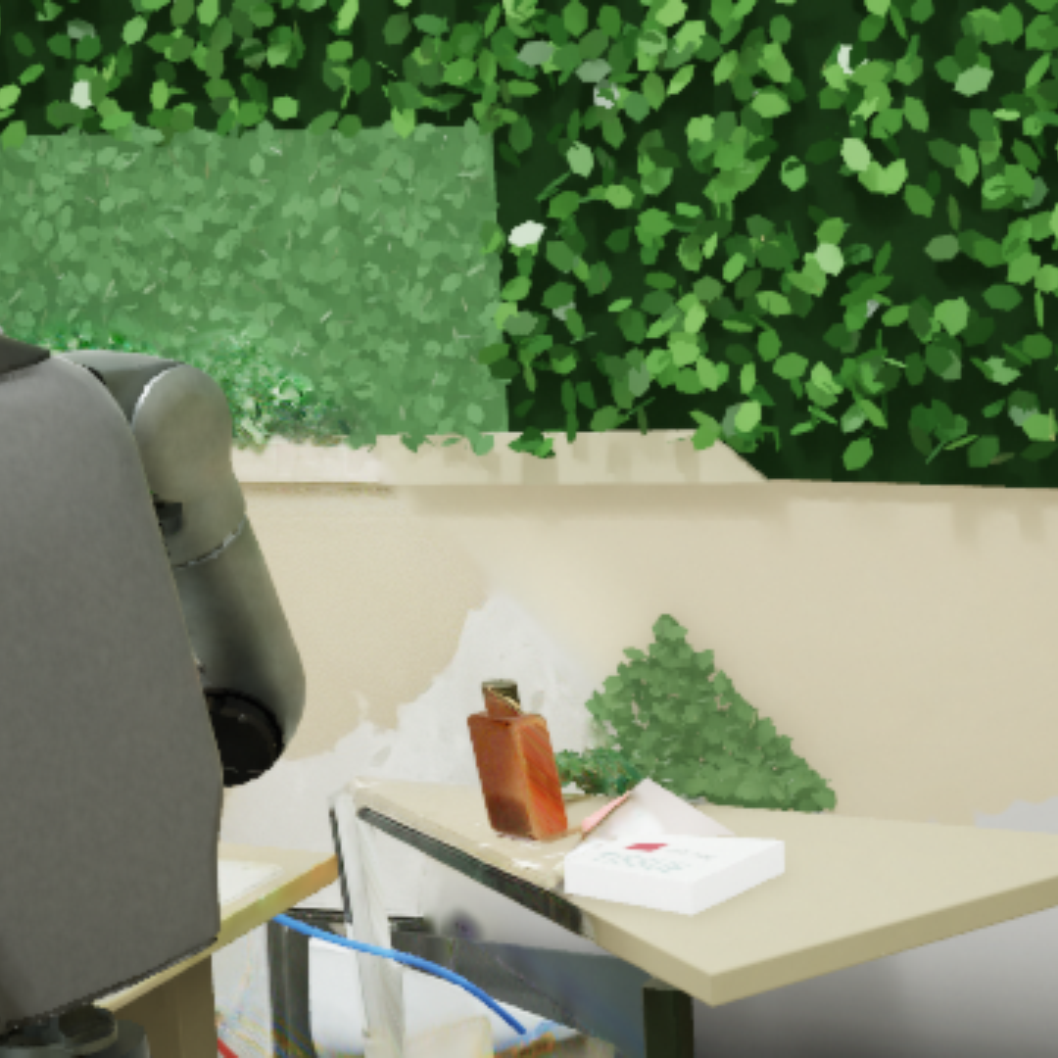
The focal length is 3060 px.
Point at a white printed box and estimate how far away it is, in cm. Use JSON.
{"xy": [683, 868], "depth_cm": 174.8}
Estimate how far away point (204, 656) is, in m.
1.575
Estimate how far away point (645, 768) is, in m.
1.975
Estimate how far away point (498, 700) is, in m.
1.857
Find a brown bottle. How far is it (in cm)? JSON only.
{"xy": [521, 794], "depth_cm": 186.6}
